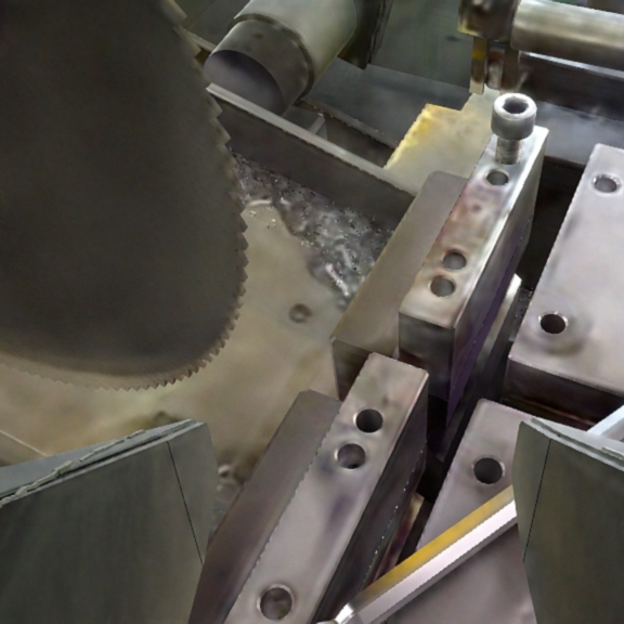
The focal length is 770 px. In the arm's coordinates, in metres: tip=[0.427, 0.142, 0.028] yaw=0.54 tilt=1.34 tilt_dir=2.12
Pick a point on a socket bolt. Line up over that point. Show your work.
Socket bolt: pixel (520, 119)
Going straight down, the gripper lands: below the image
Offset right in the image ~ 0.048 m
Offset up in the image ~ 0.168 m
Image right, in the arm's axes = (cos(yaw), sin(yaw)) = (cos(0.54), sin(0.54)) = (0.858, 0.514)
Image up, in the arm's axes = (-sin(yaw), cos(yaw)) = (-0.514, 0.858)
Move = offset right * image right + offset up * image up = 0.048 * (0.858, 0.514) + 0.168 * (-0.514, 0.858) = (-0.045, 0.169) m
Target = tip + move = (0.427, 0.142) + (-0.045, 0.169) = (0.382, 0.311) m
Distance to move = sqrt((-0.045)**2 + 0.169**2) = 0.175 m
Lined up already (within 0.02 m)? 0.175 >= 0.02, so no
